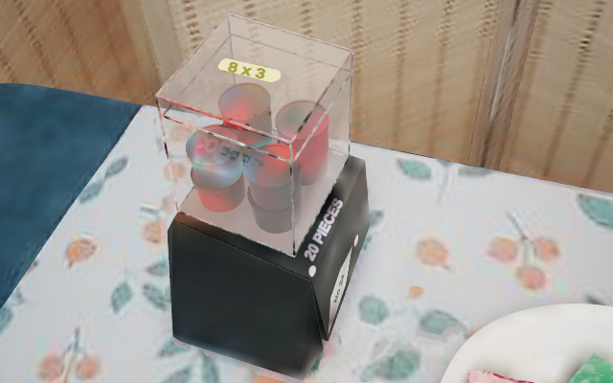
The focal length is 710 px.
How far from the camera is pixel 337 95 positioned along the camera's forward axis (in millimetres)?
410

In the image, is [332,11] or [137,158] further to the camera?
[332,11]

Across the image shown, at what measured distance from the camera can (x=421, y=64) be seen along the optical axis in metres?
0.999

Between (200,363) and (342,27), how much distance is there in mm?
523

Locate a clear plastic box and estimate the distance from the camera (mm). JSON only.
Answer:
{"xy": [277, 92], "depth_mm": 393}

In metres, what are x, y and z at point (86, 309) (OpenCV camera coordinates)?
(-0.165, 0.089, 0.530)

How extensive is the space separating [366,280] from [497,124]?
711 millimetres

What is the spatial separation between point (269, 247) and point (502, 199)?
0.697 feet

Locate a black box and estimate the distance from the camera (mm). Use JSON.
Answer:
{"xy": [296, 303], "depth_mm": 457}

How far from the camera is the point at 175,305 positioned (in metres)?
0.500

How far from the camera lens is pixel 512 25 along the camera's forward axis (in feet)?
3.330

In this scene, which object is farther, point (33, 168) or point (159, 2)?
point (159, 2)

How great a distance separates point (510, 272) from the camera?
1.727 ft

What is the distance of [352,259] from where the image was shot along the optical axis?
526 millimetres

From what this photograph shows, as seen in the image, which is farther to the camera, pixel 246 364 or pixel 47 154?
pixel 47 154

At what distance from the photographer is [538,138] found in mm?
1125

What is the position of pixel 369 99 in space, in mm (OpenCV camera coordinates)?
(90, -132, 1008)

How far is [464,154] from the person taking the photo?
121.4cm

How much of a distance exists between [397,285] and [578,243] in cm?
14.4
